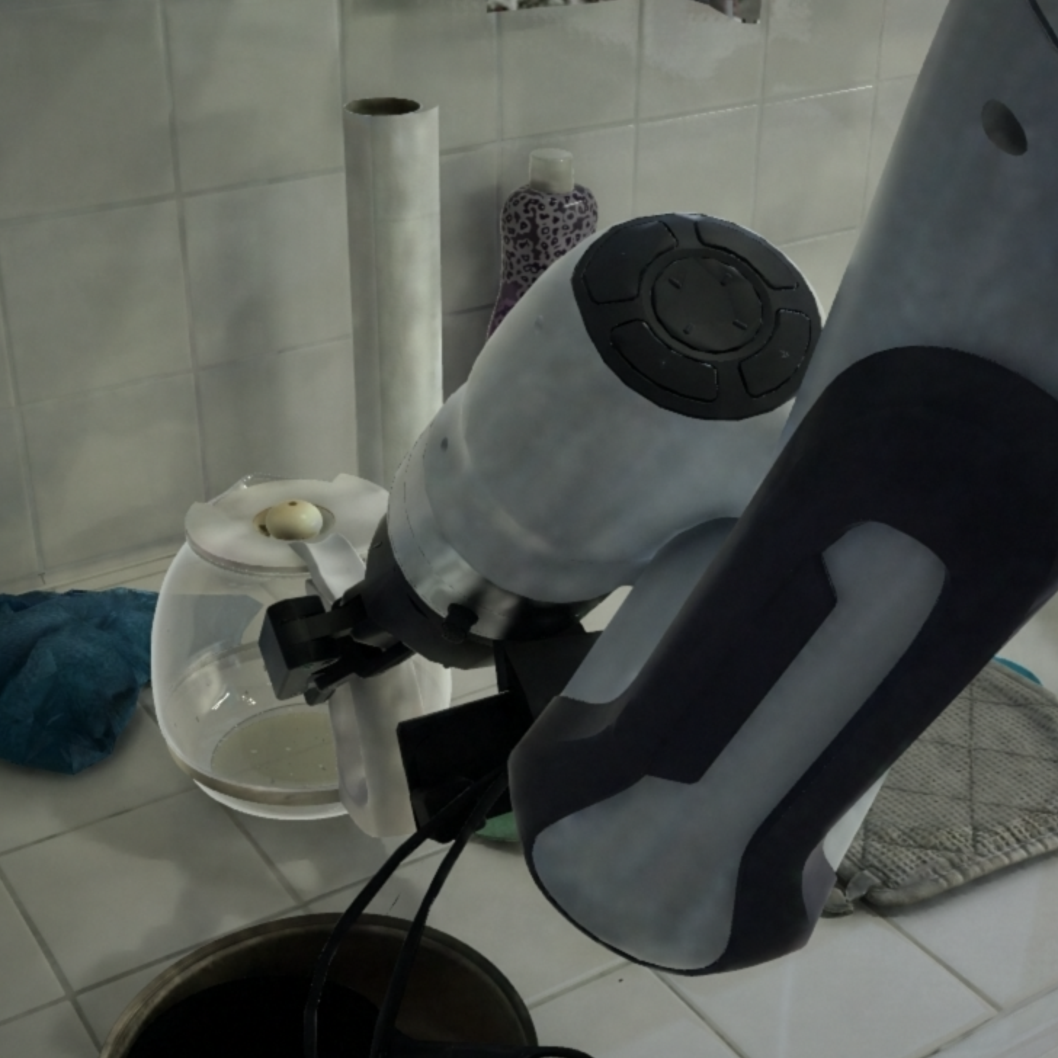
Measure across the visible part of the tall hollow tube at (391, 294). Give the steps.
Physical size ≈ 5.3 cm
Edges: (352, 295), (440, 294)
Apparent size = √((440 - 352)² + (295 - 294)²) = 88 px
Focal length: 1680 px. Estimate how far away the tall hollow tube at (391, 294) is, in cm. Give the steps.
Depth = focal length × physical size / apparent size = 1680 × 5.3 / 88 = 101.2 cm
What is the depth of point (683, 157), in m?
1.190
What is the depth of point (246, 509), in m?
0.827
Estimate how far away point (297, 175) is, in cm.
103.1
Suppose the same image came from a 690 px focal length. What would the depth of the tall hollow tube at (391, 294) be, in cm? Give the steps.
Depth = focal length × physical size / apparent size = 690 × 5.3 / 88 = 41.6 cm
